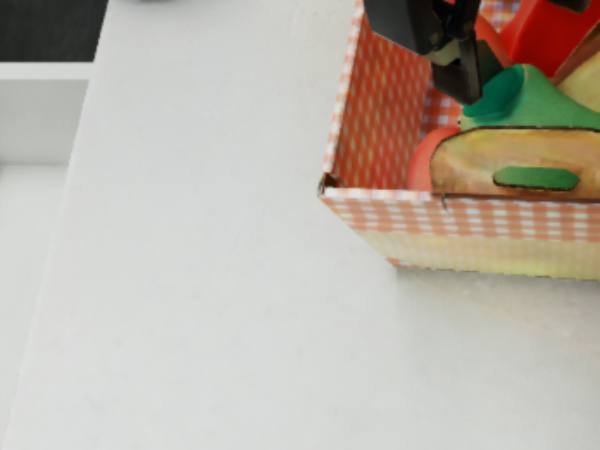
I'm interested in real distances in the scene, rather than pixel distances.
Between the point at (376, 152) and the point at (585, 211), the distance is 11.1 cm.
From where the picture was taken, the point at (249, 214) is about 66.3 cm away.
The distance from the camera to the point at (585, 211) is 53.3 cm.
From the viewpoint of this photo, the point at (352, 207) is 55.3 cm away.
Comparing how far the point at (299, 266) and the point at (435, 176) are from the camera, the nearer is the point at (435, 176).
